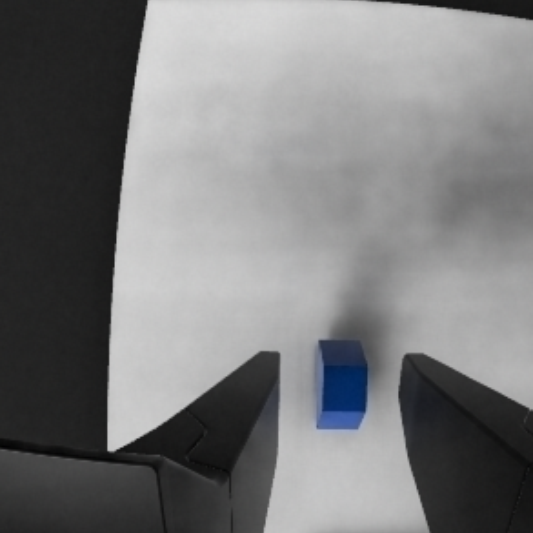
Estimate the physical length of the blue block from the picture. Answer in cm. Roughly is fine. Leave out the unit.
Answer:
2
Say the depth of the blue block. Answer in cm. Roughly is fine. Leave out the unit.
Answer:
11
